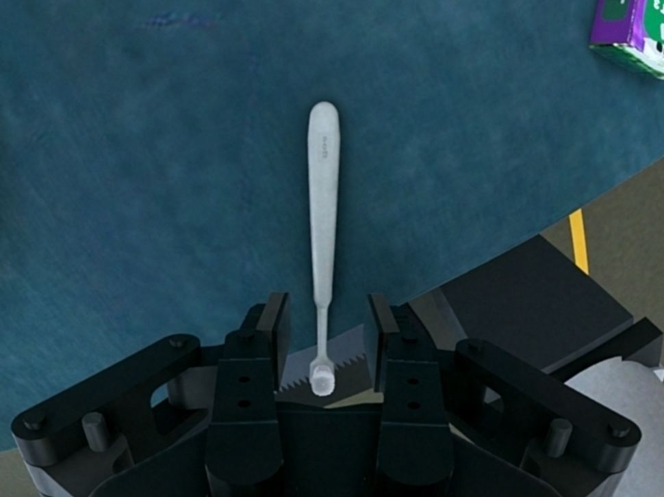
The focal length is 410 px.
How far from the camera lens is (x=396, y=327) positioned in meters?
0.124

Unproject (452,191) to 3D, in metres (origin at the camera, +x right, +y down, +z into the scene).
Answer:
(0.069, -0.032, 0.225)

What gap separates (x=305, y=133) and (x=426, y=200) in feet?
0.253

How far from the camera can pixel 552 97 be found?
203 millimetres

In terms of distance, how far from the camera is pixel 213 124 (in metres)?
0.200

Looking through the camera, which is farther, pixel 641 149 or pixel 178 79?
pixel 641 149

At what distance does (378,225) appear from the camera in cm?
23.1

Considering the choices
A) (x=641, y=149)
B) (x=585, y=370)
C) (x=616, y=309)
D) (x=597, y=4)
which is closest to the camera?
(x=597, y=4)

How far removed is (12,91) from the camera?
0.585 ft

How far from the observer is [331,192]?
21.5 centimetres

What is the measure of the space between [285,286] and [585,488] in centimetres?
20.1

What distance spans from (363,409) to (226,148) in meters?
0.161

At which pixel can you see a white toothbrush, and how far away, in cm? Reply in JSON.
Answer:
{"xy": [324, 385], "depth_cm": 26.3}

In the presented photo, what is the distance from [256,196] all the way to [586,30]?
22.0cm

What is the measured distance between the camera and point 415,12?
0.181 m

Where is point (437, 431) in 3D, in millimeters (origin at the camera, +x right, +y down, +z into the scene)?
(18, 31, 64)

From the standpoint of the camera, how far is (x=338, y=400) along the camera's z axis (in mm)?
1050

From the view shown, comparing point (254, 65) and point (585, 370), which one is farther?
point (585, 370)
